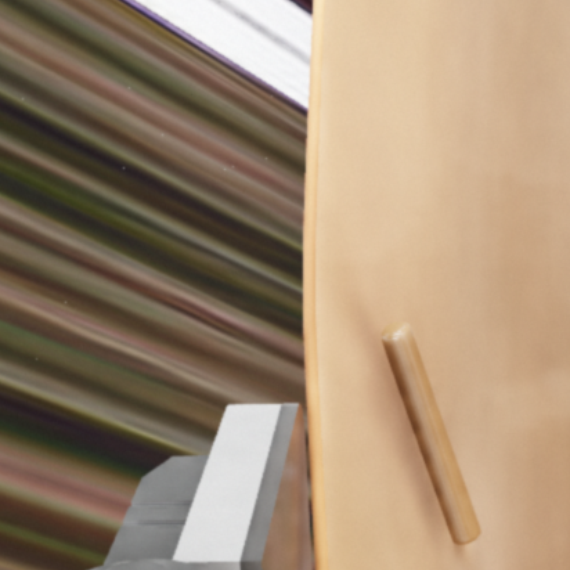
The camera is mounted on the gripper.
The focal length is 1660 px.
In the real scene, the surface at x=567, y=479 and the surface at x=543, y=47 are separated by 2.5 inches, point to point.
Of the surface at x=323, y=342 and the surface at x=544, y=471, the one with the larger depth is the surface at x=544, y=471.
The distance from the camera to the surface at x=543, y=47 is 9.6 inches.
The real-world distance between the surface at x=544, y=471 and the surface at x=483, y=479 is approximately 1.1 inches.
